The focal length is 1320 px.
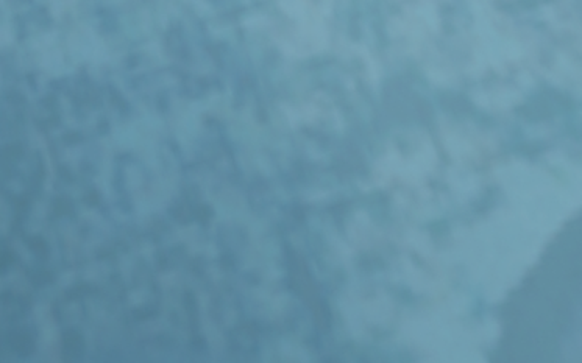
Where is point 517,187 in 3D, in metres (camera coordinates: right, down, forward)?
(0.043, 0.001, 0.252)

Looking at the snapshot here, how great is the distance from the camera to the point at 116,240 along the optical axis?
258 millimetres

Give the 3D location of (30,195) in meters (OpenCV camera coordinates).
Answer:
(-0.051, 0.003, 0.263)

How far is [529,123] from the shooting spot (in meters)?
0.256

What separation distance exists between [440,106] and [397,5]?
24 mm

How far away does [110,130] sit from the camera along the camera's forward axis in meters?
0.266

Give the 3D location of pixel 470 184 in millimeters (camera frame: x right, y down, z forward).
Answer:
(34, 1, 253)

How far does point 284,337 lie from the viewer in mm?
247

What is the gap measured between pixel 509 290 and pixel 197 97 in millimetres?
73

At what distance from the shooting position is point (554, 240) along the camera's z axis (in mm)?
248

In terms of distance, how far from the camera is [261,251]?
25.3 cm

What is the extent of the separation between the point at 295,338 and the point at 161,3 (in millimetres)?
77

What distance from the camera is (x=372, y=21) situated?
26.8 centimetres

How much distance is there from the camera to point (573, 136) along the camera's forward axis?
25.5 cm

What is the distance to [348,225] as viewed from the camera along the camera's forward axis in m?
0.253
